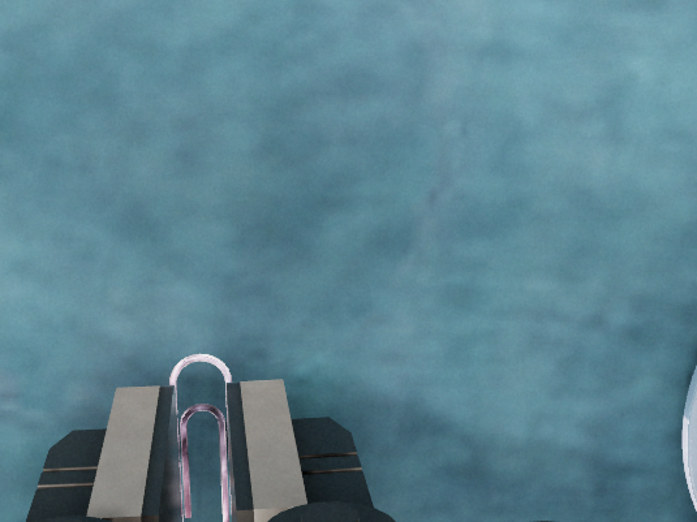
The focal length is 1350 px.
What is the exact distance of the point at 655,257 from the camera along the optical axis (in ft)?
0.570

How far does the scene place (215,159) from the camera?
16.5 centimetres

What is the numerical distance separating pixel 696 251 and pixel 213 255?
0.203 ft

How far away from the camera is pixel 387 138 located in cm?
16.6

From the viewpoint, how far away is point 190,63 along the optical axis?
0.529 ft

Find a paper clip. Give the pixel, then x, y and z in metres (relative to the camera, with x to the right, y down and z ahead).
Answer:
(185, 425), at (-0.019, 0.019, 0.160)

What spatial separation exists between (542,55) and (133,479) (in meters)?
0.073

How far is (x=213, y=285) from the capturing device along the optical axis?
6.65 inches

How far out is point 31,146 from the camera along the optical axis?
16.2cm

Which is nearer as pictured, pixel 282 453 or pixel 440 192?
pixel 282 453

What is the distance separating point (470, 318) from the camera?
0.174m

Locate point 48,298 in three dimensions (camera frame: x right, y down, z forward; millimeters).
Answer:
(-37, 5, 167)

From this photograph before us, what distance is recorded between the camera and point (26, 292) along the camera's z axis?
167 mm

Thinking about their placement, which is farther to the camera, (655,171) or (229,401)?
(655,171)

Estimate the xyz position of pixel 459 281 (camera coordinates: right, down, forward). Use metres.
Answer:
(0.014, 0.003, 0.172)

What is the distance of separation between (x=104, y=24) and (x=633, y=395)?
83 millimetres

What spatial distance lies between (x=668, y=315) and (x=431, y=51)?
0.047 metres
